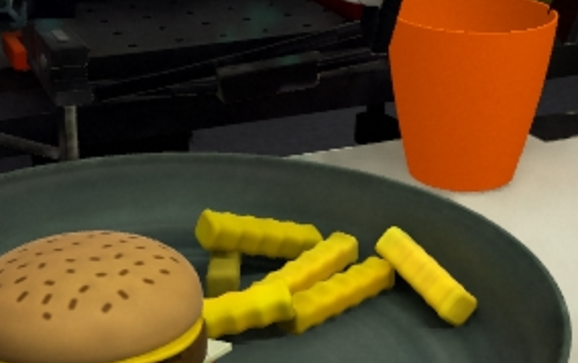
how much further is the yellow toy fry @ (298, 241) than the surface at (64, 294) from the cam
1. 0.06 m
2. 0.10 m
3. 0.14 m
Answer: 3
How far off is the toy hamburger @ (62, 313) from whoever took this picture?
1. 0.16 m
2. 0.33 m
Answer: 2
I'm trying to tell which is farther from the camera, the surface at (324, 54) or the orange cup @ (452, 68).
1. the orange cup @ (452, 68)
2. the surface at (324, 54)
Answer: 2
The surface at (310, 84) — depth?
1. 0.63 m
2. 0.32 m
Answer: 1
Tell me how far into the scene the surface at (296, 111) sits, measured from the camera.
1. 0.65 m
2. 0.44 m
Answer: 1
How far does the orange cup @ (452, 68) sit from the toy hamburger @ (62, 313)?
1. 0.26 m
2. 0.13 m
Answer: 1
